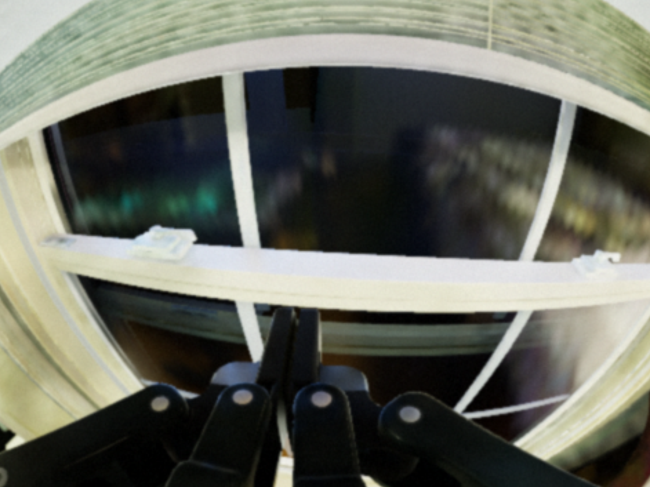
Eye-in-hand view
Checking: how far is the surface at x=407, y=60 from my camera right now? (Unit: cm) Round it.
Around 8 cm.
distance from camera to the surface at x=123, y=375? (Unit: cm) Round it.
Around 37 cm.
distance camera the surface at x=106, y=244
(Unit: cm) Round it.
Around 23 cm.
